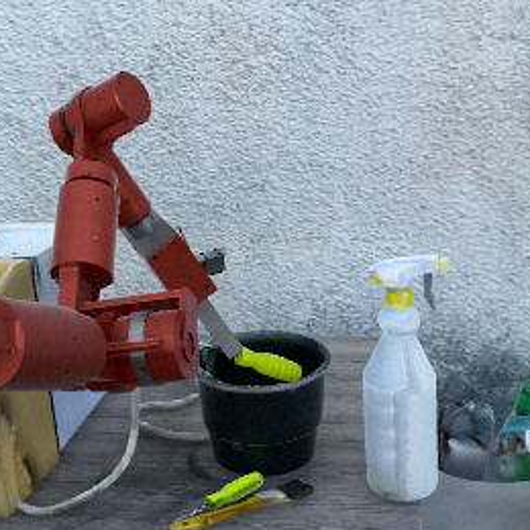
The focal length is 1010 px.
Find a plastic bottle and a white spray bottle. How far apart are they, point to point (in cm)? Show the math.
Plastic bottle: at (459, 439), depth ≈ 188.8 cm
White spray bottle: at (402, 378), depth ≈ 107.1 cm
Gap across the image ≈ 30.9 cm
Depth gap = 188.8 - 107.1 = 81.7 cm
Distance = sqrt(gap across the image^2 + depth gap^2) = sqrt(30.9^2 + 81.7^2) = 87.3 cm
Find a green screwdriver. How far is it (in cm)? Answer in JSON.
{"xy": [243, 357], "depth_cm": 116.1}
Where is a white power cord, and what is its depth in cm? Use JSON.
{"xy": [186, 435], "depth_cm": 129.1}
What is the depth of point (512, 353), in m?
2.056
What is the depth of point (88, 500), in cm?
118.4
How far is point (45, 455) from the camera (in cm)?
124.1
